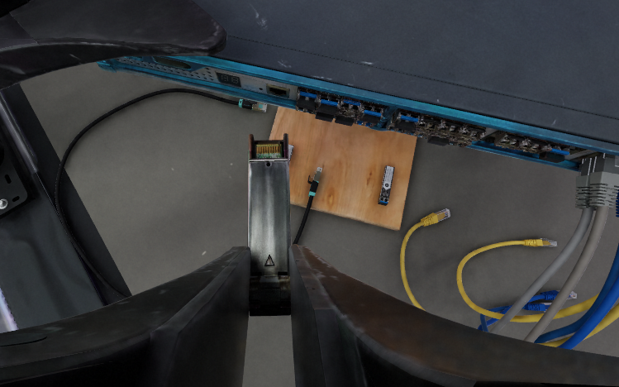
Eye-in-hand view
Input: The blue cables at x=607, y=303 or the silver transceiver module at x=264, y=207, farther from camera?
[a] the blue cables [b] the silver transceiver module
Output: a
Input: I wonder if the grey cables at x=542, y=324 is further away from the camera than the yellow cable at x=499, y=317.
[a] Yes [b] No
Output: b
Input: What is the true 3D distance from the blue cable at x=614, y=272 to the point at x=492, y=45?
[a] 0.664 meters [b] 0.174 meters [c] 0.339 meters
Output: b
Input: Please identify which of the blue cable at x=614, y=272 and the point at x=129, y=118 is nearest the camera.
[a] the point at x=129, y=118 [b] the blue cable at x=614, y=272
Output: b
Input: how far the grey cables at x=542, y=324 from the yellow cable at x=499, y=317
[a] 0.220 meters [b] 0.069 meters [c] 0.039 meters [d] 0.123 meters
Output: b
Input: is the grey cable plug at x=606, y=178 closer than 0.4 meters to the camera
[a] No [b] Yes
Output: b
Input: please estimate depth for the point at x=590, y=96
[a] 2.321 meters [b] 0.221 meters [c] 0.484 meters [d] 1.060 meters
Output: b
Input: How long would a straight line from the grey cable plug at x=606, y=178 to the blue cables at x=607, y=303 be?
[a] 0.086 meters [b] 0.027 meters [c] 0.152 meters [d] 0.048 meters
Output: a
